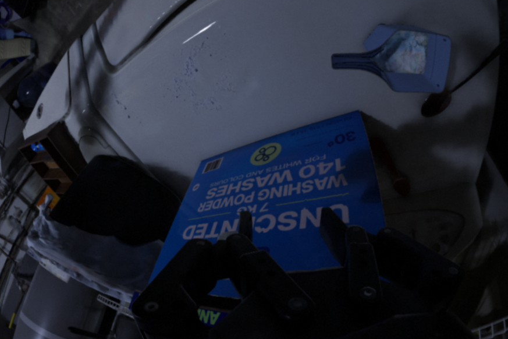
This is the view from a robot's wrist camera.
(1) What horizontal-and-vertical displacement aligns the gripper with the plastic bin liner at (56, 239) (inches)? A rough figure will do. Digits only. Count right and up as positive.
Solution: -13, -4
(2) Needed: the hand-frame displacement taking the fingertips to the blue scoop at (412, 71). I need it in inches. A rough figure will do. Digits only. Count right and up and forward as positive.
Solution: 6, 5, 2
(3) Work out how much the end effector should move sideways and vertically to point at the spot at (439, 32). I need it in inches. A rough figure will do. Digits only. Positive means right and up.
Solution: 8, 8
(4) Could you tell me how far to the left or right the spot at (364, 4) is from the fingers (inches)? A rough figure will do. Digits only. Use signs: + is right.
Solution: 4
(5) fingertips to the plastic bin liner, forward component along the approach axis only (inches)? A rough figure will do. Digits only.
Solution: 3
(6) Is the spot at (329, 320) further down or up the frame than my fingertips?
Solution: down
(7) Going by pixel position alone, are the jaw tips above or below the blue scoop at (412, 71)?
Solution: below
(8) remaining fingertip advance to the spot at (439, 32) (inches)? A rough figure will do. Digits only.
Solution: 2
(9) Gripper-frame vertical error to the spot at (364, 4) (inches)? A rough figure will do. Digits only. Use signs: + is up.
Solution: 8
